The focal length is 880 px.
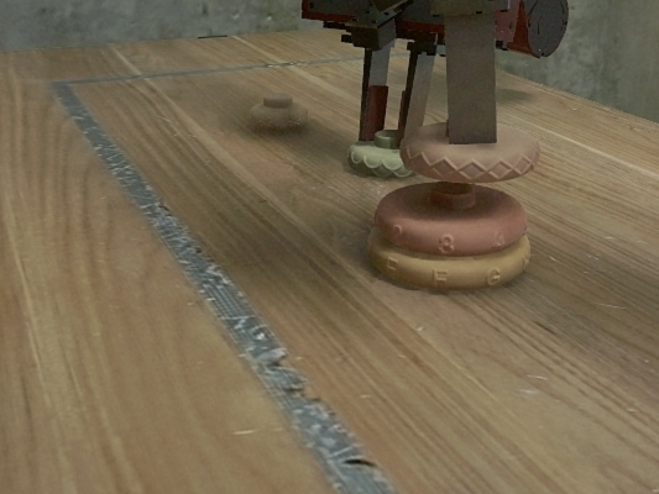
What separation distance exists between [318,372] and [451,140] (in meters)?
0.148

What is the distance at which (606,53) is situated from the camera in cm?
151.8

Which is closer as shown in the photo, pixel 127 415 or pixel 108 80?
pixel 127 415

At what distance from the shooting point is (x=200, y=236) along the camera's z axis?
0.546 m

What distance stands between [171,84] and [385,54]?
0.356m

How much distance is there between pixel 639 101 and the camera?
5.199ft

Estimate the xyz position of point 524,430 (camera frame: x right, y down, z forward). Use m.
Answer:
(0.079, 0.074, 0.353)

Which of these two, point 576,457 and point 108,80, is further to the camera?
point 108,80

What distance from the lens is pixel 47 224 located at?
56.6 centimetres

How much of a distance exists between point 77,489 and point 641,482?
0.207m

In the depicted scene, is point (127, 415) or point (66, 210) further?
point (66, 210)

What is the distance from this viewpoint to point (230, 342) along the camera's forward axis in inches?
16.59

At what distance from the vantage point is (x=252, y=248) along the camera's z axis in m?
0.528

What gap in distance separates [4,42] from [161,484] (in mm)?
960

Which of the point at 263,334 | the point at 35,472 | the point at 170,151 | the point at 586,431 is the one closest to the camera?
the point at 35,472

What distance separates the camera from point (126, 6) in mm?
1184

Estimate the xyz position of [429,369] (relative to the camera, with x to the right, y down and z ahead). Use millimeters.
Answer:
(45, 56, 397)

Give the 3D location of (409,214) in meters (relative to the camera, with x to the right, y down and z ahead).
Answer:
(0.044, -0.018, 0.480)

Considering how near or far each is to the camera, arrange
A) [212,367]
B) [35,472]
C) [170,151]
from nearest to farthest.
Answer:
[35,472]
[212,367]
[170,151]

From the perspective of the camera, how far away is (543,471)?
329 millimetres

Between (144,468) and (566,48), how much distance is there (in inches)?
51.73

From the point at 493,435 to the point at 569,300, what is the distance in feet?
0.444

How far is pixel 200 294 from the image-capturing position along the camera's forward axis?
47.0 cm
